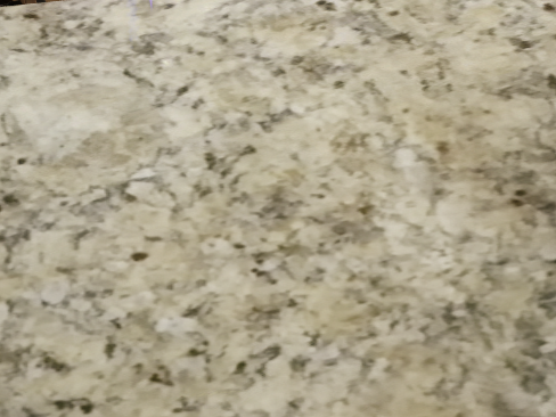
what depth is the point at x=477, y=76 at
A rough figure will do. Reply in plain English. That's 40 inches.
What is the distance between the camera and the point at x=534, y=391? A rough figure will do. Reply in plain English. That's 34 inches.
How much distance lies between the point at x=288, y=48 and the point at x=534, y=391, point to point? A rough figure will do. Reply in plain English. Looks like 9 inches.
